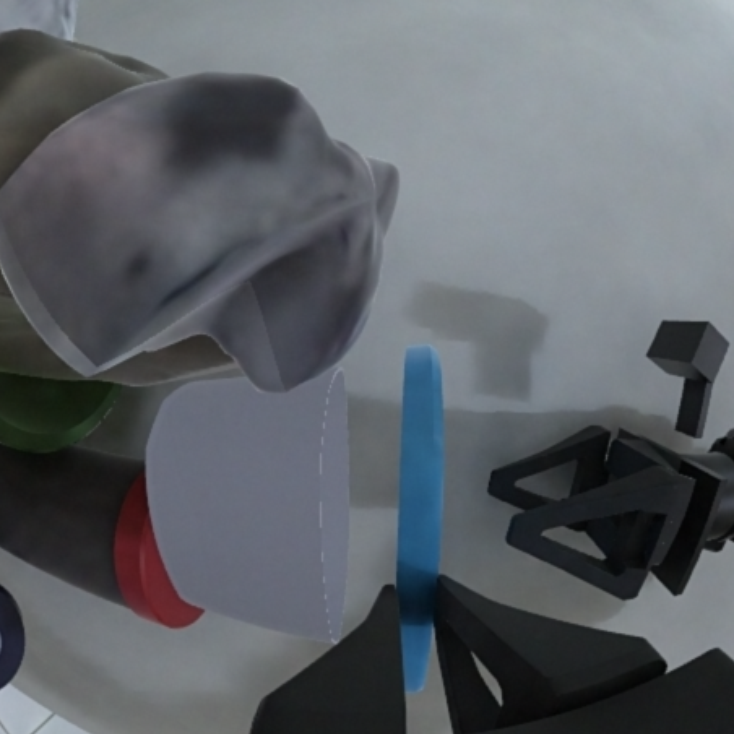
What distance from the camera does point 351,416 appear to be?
0.805 ft

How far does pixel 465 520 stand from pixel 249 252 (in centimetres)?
23.3

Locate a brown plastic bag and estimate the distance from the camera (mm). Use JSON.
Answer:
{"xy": [202, 244], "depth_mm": 54}

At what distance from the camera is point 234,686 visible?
0.854 ft

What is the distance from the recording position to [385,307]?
0.242m

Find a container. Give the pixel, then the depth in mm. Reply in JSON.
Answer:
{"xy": [228, 556], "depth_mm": 141}

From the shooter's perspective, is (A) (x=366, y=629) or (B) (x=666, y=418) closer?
(A) (x=366, y=629)

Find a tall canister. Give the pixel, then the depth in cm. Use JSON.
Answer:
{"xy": [33, 500], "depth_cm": 14.6}

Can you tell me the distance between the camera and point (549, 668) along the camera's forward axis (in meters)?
0.040

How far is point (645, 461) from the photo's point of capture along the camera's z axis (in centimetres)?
16.2

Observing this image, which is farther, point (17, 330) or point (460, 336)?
point (460, 336)

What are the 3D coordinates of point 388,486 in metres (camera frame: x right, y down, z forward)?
(0.014, 0.077, 0.246)

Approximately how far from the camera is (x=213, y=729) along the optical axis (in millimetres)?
266

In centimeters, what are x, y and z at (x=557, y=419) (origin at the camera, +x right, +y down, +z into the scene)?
(12.6, 3.8, 23.9)

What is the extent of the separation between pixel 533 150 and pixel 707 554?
384mm

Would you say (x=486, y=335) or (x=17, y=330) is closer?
(x=17, y=330)

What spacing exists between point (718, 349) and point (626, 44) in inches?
12.28

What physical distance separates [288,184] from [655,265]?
0.287m

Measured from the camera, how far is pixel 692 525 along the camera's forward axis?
135 millimetres

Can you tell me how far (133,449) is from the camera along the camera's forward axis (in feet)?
0.836
